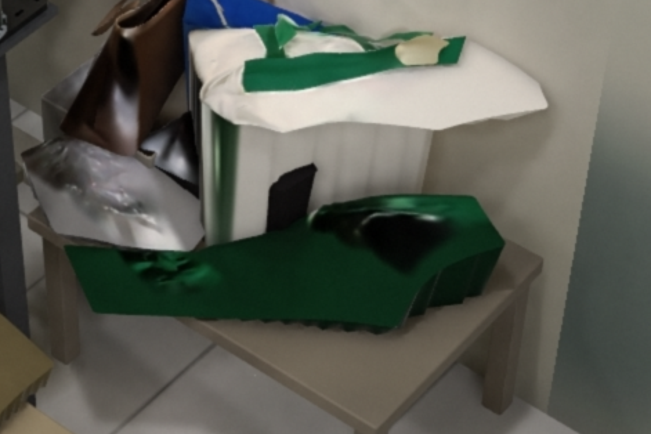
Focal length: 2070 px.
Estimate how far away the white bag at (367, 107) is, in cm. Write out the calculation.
True size: about 45.3 cm
Endpoints: (195, 139), (529, 77)
Apparent size = sqrt((529 - 195)^2 + (139 - 77)^2) = 340 px
Distance from the camera = focal length * true size / apparent size = 2070 * 45.3 / 340 = 275.8 cm
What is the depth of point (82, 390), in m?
3.214
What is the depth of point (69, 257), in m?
2.981
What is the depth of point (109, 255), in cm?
296.9
